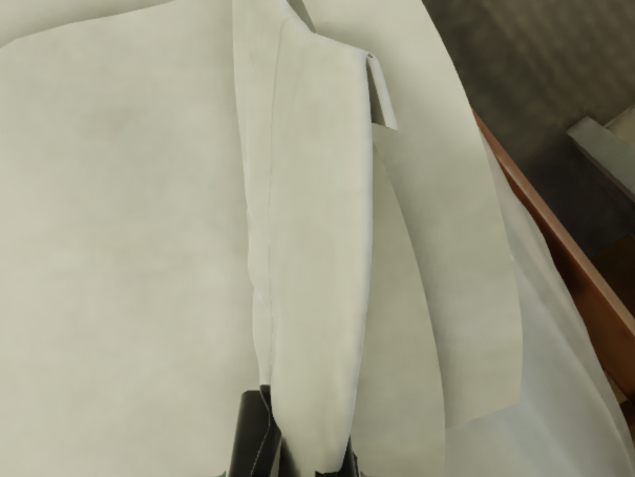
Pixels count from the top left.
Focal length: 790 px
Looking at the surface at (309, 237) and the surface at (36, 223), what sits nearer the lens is the surface at (309, 237).
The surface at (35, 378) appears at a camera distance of 19.5 cm.
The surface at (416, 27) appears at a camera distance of 18.5 cm.
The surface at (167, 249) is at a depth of 18.6 cm.
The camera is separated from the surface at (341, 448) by 12.1 cm.
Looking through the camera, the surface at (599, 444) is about 37.9 cm away.
